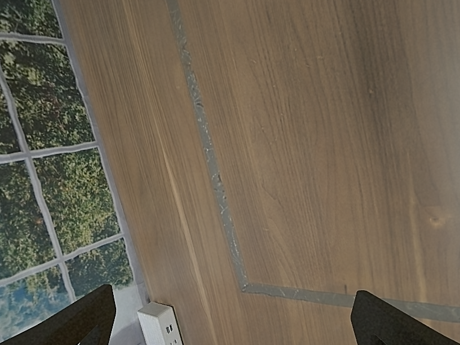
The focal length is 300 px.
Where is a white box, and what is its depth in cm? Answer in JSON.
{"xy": [158, 341], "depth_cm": 62.8}
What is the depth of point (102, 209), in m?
0.63
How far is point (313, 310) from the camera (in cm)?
43.0
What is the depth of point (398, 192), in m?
0.32
